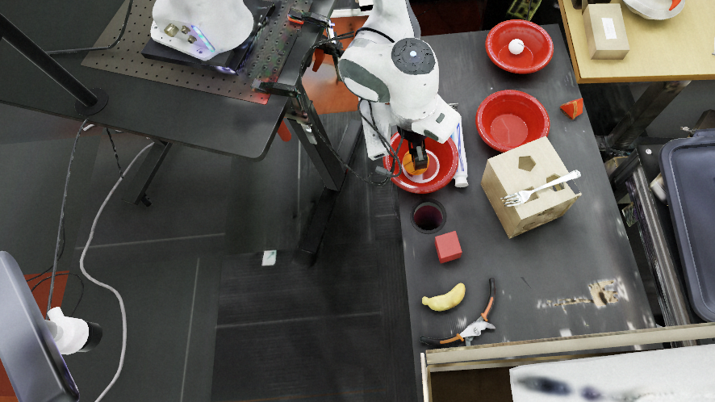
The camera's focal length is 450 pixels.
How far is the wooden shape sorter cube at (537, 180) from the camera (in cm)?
100.3
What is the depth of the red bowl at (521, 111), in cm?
113.1
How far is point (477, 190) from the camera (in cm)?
106.8
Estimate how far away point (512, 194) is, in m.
0.905
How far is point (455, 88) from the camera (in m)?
1.199
